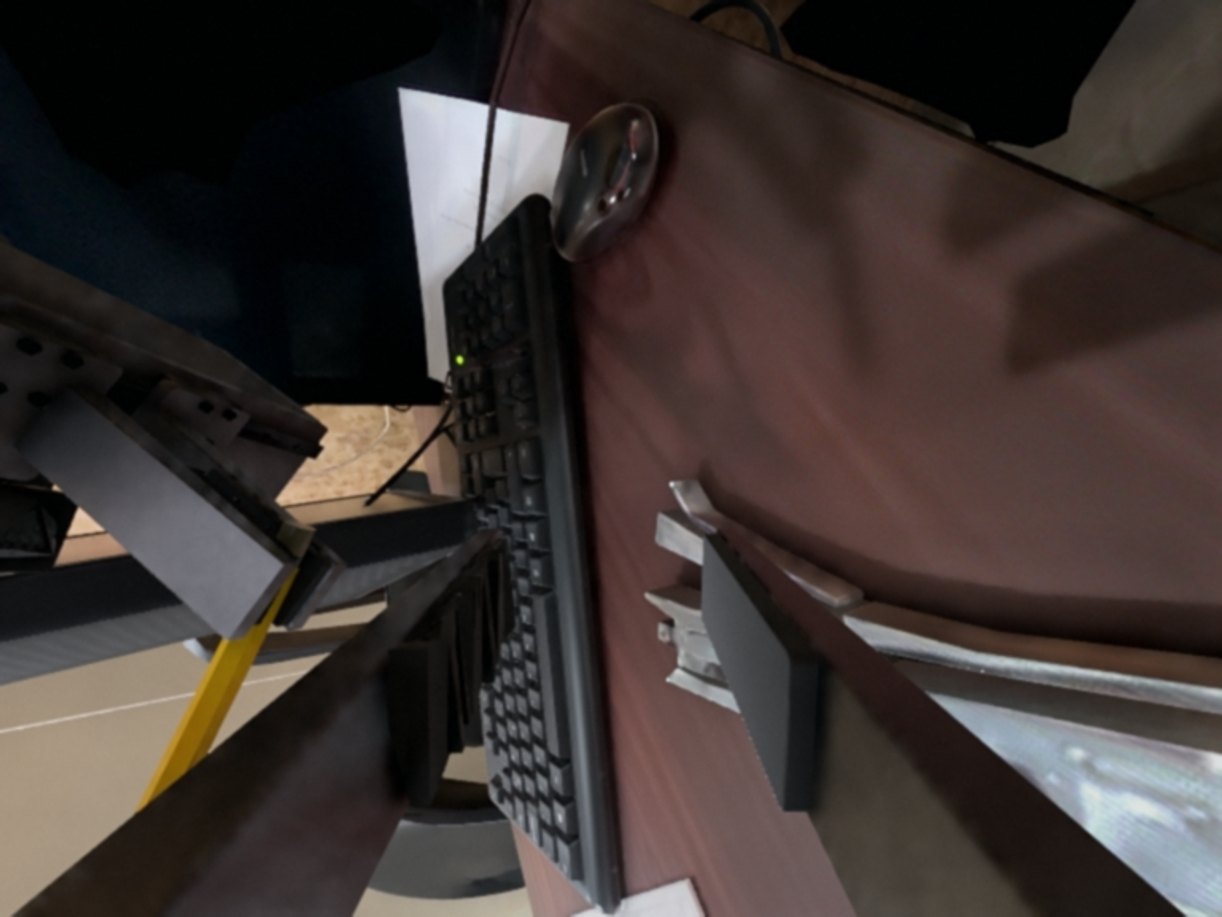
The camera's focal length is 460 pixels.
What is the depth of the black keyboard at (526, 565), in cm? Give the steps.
Actual size ~ 43.2 cm
Endpoints: (493, 229), (557, 869)
Size in the image = sqrt((557 - 493)**2 + (869 - 229)**2) = 643 px
Depth = focal length * actual size / size in the image = 460 * 43.2 / 643 = 30.9 cm
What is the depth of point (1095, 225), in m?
0.101
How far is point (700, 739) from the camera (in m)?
0.219
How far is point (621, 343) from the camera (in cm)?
25.6
